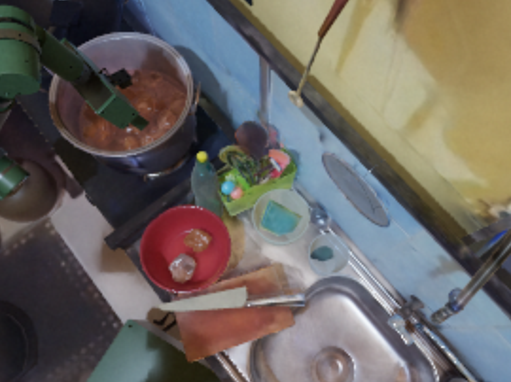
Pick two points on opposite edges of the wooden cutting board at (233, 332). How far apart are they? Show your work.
Physical size ≈ 21.7 cm
Opposite edges: (180, 335), (281, 330)
Size in pixels = sqrt((281 - 180)^2 + (335 - 330)^2) = 101 px
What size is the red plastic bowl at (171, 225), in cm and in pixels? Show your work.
Physical size ≈ 19.8 cm
Opposite edges: (140, 248), (230, 248)
Size in pixels = 230 - 140 = 90 px
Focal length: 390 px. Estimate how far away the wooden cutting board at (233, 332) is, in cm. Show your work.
Distance from the camera = focal length * physical size / size in pixels = 390 * 21.7 / 101 = 83.8 cm
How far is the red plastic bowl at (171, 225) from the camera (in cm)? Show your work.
Distance from the camera = focal length * physical size / size in pixels = 390 * 19.8 / 90 = 85.8 cm
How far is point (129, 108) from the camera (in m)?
0.664
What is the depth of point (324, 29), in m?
0.507
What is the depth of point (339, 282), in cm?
100.8
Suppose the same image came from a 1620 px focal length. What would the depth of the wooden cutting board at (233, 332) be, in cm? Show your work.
Distance from the camera = focal length * physical size / size in pixels = 1620 * 21.7 / 101 = 348.1 cm
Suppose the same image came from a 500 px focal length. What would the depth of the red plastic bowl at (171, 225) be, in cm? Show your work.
Distance from the camera = focal length * physical size / size in pixels = 500 * 19.8 / 90 = 110.0 cm
